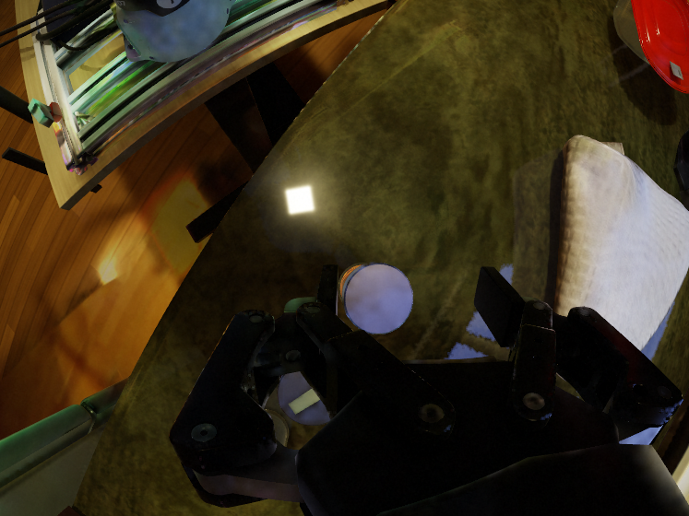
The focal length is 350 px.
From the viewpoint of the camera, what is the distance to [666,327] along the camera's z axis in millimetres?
318

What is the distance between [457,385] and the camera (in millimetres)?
85

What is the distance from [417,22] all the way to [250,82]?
900mm

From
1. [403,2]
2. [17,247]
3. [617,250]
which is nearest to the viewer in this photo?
[617,250]

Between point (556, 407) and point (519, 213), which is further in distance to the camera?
point (519, 213)

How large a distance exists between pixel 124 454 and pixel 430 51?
1.742 ft

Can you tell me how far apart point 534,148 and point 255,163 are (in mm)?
693

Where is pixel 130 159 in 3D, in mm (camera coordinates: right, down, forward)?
(-855, -394, 1198)

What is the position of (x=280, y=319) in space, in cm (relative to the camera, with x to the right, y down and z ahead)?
(-2.2, 2.1, 11.9)

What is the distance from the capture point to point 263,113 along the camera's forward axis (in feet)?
3.460

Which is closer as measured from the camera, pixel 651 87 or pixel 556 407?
pixel 556 407

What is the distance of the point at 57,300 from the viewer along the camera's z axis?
3.769 ft

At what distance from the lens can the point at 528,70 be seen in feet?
1.062

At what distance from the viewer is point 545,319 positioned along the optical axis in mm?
109

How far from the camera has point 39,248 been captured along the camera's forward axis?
3.788 ft

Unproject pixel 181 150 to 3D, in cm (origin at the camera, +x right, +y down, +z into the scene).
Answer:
(-62.3, -41.2, 121.1)

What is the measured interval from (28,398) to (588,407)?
1986mm

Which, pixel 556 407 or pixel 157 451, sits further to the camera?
pixel 157 451

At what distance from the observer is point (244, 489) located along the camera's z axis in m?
0.067

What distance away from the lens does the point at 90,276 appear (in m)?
1.165

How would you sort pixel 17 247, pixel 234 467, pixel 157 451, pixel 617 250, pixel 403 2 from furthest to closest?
pixel 17 247, pixel 403 2, pixel 157 451, pixel 617 250, pixel 234 467

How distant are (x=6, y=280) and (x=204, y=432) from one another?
6.248 feet

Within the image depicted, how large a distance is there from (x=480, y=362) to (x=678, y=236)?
1.213 feet
